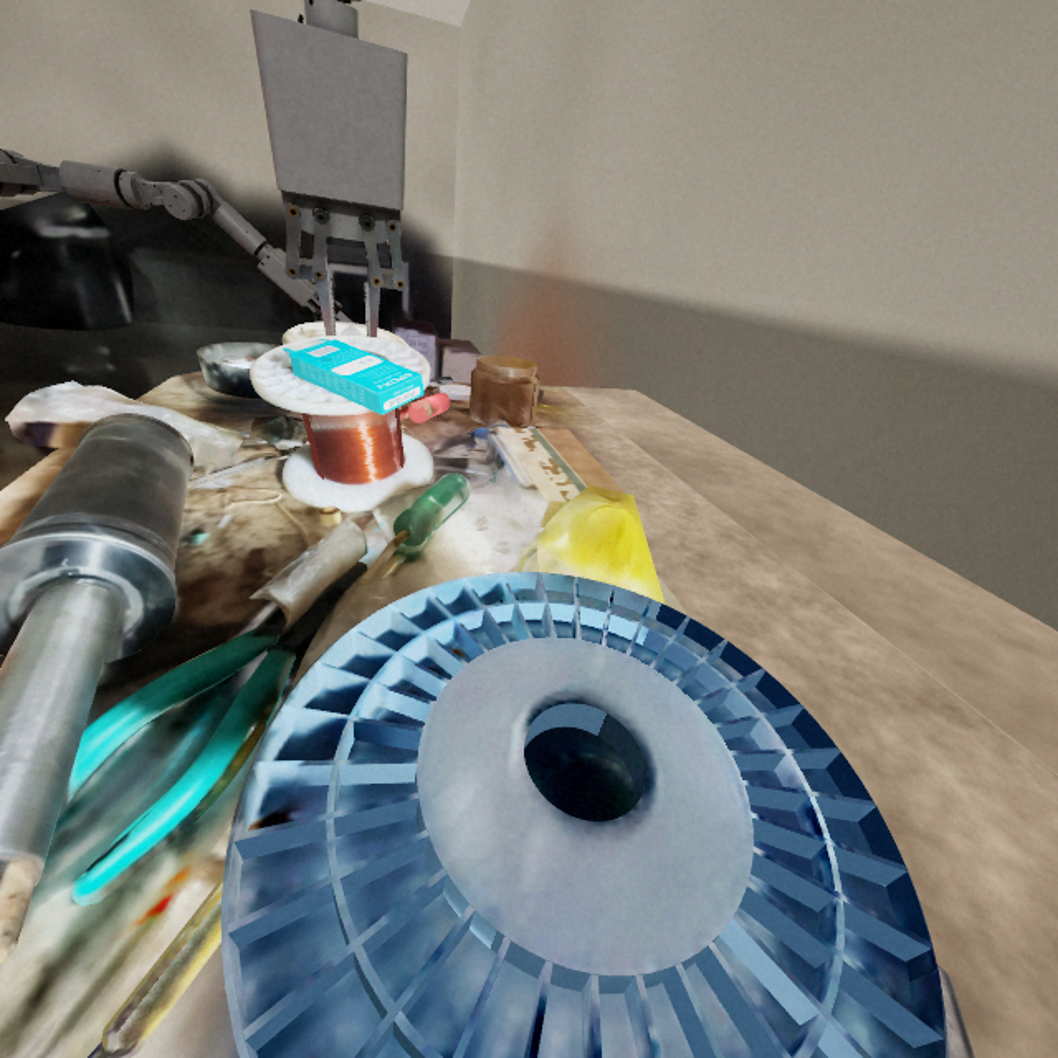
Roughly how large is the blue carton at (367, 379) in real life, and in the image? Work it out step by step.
Actual size ≈ 10.3 cm
Endpoints: (286, 347), (414, 399)
Size in pixels = √((414 - 286)² + (399 - 347)²) = 138 px
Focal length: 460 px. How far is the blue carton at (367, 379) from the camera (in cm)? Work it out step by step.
Depth = focal length × actual size / size in pixels = 460 × 10.3 / 138 = 34.3 cm
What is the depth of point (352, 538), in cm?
29.3
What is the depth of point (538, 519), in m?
0.357
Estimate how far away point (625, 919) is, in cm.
7.6
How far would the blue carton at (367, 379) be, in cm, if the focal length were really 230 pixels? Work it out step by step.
Depth = focal length × actual size / size in pixels = 230 × 10.3 / 138 = 17.2 cm
